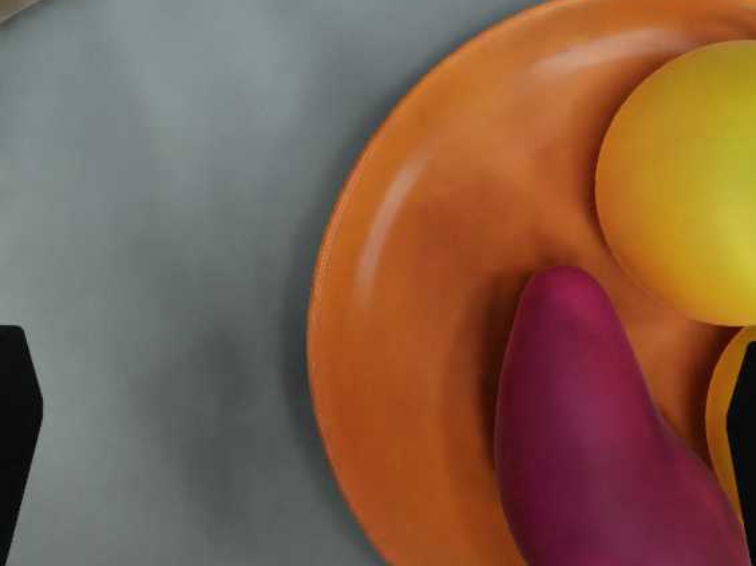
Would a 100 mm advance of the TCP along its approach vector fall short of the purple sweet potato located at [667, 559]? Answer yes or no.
No.

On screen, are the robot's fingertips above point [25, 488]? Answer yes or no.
Yes.

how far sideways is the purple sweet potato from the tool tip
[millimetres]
Right by 63 mm.

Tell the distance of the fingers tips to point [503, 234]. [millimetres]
Around 165 mm.

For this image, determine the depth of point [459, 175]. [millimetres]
Around 267 mm.

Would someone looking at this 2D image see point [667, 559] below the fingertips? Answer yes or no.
Yes.

